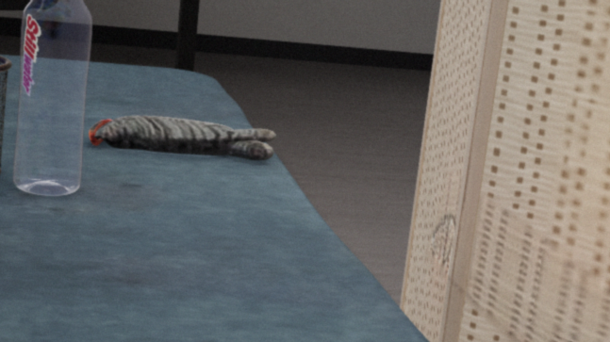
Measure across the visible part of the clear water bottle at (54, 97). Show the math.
Real size ≈ 5.3 cm
Endpoints: (18, 95), (85, 99)
Size in the image = √((85 − 18)² + (99 − 95)²) = 67 px
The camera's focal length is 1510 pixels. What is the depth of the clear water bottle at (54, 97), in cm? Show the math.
Distance = focal length × real size / size in the image = 1510 × 5.3 / 67 = 119.4 cm
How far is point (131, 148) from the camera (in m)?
1.43
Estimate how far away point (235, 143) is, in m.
1.44
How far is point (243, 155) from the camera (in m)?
1.44
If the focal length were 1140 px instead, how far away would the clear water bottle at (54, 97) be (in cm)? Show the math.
Distance = focal length × real size / size in the image = 1140 × 5.3 / 67 = 90.2 cm
